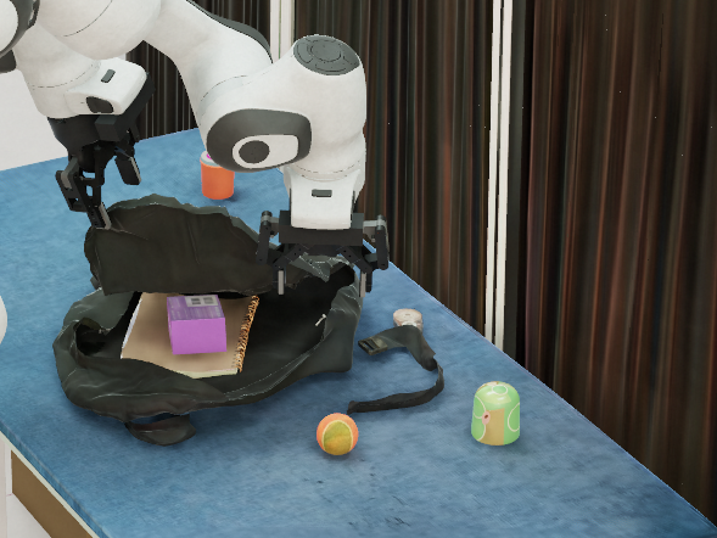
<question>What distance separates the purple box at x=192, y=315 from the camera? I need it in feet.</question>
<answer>13.8ft.</answer>
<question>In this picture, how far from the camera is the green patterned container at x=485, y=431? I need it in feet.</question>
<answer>13.4ft.</answer>
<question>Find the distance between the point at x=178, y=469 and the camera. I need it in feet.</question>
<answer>13.2ft.</answer>
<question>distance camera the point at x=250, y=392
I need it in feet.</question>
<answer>13.4ft.</answer>
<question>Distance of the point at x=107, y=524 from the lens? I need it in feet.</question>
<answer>12.9ft.</answer>
